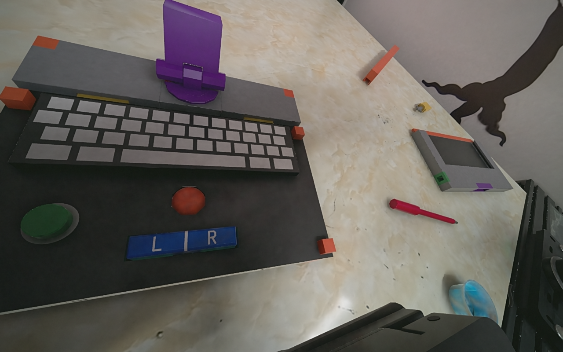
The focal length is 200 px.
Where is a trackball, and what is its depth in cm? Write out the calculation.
Position in the image: (185, 200)
Edge pixels: (178, 190), (198, 211)
Size in the image = √((198 - 178)² + (211 - 190)²) = 29 px
Real size ≈ 2.0 cm
Distance from the camera = focal length · real size / size in the image = 200 · 2.0 / 29 = 13.8 cm
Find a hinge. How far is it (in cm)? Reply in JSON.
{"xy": [196, 44], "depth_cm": 15.7}
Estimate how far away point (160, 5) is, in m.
0.286
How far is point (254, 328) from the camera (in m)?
0.152
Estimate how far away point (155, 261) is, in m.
0.116
